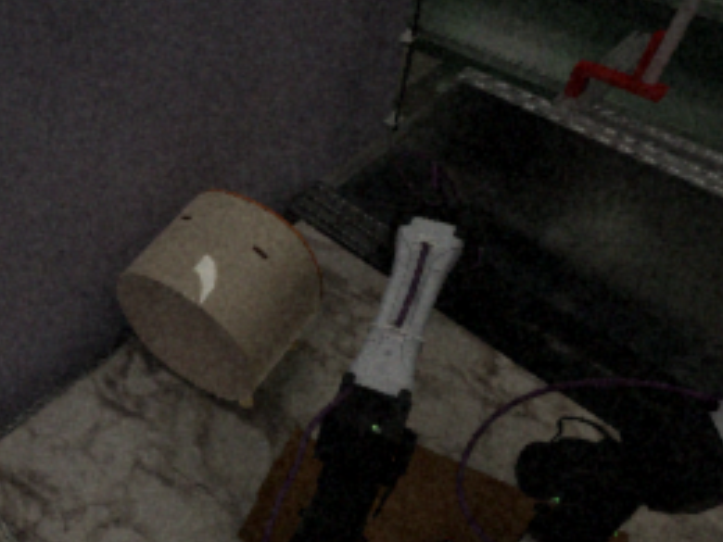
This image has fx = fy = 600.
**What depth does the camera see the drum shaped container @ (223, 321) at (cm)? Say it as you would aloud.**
Sixty-nine centimetres.

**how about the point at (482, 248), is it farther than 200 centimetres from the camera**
No.

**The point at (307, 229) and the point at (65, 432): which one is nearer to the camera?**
The point at (65, 432).

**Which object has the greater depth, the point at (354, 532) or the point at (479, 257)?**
The point at (479, 257).

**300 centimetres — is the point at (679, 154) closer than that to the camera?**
Yes.

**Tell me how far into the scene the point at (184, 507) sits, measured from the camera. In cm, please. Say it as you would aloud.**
Seventy-five centimetres.

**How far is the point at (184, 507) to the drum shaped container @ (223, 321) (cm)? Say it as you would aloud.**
Twenty-eight centimetres.

